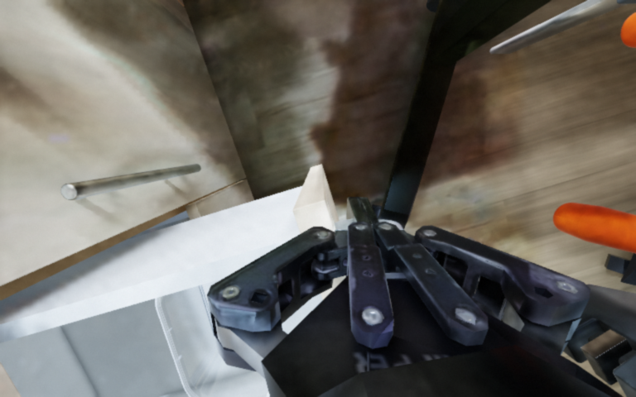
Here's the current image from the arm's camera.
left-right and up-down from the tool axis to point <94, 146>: left by 23.7 cm, then up by 1.7 cm
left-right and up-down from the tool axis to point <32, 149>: left by 23.9 cm, then up by 2.8 cm
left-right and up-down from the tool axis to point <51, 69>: left by 25.8 cm, then up by 8.5 cm
